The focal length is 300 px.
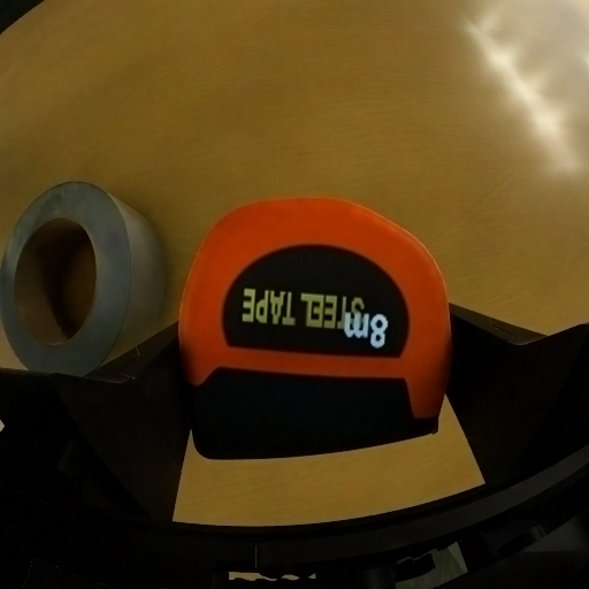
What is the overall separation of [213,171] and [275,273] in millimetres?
148

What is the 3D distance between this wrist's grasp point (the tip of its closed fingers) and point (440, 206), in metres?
0.15

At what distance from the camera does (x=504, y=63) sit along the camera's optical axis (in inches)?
8.04

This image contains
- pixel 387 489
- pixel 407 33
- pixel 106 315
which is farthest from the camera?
pixel 407 33

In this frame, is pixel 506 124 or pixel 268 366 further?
pixel 506 124

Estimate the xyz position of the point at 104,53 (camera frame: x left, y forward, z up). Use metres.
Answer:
(0.202, 0.197, 0.255)

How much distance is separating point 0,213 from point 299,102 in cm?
30.4

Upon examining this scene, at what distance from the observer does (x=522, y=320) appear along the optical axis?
19.0 cm

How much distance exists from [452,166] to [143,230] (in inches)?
8.85

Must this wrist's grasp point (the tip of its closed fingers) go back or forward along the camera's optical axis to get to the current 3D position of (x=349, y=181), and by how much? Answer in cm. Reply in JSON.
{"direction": "forward", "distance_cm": 8.1}

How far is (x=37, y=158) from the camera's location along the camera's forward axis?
19.0 cm

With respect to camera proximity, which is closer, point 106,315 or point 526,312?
point 106,315

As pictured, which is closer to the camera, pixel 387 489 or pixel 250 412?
pixel 250 412

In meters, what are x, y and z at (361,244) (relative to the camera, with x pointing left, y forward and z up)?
(-0.018, 0.078, 0.013)

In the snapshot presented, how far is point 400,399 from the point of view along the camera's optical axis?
0.248 feet

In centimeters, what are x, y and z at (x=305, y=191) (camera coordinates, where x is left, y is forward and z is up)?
(-0.7, 19.1, 6.9)

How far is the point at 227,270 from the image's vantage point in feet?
0.25

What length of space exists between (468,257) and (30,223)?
0.30 metres

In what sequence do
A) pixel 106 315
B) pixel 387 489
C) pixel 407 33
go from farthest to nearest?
pixel 407 33 > pixel 387 489 > pixel 106 315

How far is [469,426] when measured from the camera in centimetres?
7.5

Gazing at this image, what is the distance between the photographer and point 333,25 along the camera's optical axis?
201 mm

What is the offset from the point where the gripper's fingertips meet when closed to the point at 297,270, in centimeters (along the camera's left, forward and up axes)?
(0.4, -3.4, 1.4)

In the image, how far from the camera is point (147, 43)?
19.7 centimetres

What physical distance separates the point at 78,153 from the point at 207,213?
0.473ft

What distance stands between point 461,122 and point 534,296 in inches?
6.21

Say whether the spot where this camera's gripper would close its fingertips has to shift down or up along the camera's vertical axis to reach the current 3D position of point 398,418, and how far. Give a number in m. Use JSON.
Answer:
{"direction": "down", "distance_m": 0.026}

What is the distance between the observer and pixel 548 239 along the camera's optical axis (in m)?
0.19
